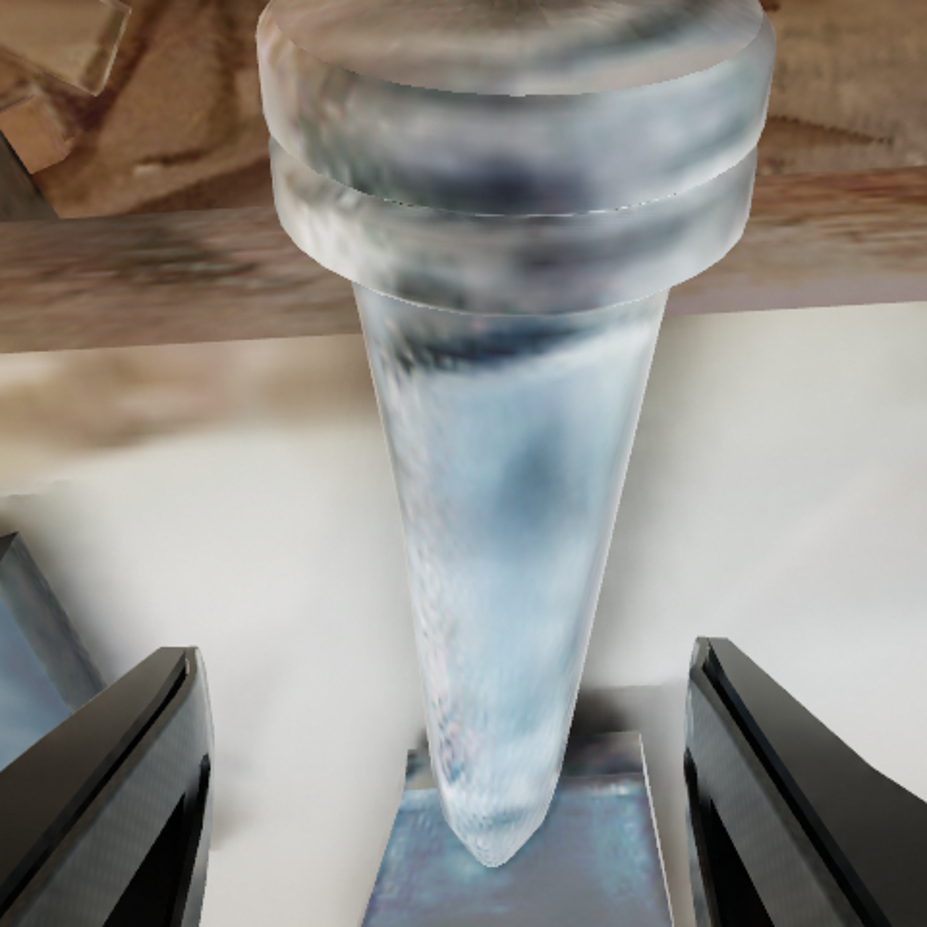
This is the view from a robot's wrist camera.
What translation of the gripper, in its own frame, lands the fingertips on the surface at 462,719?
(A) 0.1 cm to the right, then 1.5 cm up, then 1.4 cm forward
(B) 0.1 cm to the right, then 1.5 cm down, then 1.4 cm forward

B

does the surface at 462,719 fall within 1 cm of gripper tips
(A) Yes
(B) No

B

